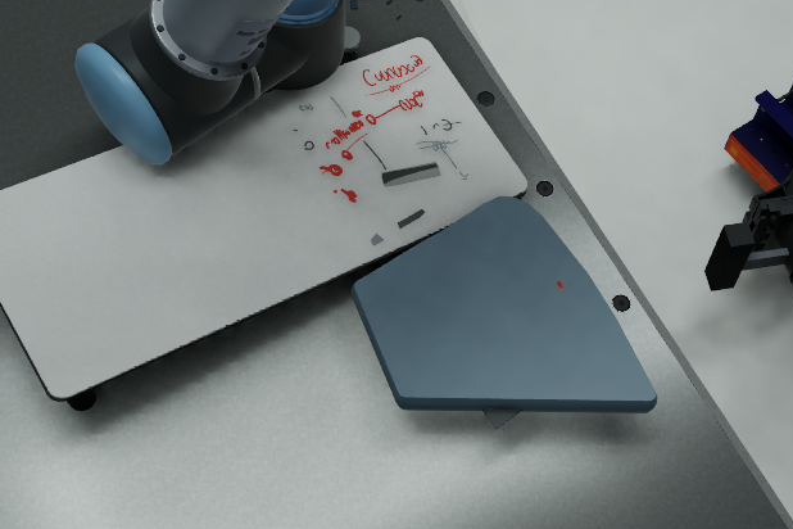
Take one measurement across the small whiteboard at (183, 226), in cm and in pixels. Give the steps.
Real size ≈ 45.6 cm
Edges: (3, 308), (469, 98)
Apparent size = sqrt((469 - 3)^2 + (308 - 98)^2) = 511 px
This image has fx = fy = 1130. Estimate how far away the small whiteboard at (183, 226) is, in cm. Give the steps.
Distance = focal length * real size / apparent size = 1130 * 45.6 / 511 = 100.8 cm
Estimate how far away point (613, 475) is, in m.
0.982
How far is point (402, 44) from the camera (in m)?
1.095
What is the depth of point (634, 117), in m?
1.358
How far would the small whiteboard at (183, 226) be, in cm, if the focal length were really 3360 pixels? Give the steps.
Distance = focal length * real size / apparent size = 3360 * 45.6 / 511 = 299.8 cm
